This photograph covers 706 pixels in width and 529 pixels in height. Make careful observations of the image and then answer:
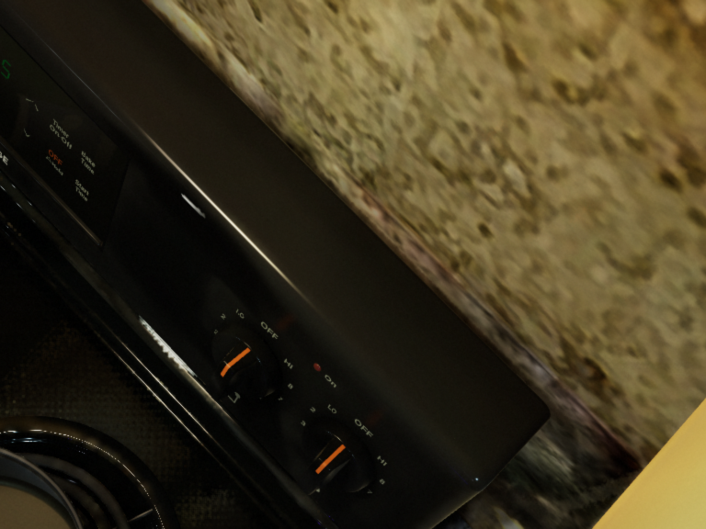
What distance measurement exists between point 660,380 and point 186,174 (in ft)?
0.856

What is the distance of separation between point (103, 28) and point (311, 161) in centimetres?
13.5

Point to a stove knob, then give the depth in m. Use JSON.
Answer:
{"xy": [324, 440], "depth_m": 0.557}

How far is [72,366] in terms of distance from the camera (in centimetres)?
78.6

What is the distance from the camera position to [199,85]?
56.1cm

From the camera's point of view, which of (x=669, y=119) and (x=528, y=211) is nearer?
(x=669, y=119)

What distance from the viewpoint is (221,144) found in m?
0.550

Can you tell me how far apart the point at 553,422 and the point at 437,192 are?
0.164m

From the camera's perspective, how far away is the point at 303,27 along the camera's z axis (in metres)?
0.489

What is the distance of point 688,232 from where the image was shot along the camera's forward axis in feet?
1.221

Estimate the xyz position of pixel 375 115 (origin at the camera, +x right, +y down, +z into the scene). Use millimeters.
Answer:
(11, -72, 493)

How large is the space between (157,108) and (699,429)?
0.372 metres

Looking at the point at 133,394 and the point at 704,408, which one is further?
the point at 133,394

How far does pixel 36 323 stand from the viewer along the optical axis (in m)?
0.793

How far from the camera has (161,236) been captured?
580 mm

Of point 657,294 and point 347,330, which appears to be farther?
point 347,330

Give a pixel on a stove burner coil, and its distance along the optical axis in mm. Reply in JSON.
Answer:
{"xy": [77, 473], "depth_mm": 749}

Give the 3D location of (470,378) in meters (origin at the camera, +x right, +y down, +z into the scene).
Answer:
(0.061, 0.059, 0.526)

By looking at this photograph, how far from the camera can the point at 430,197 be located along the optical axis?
50.8 centimetres
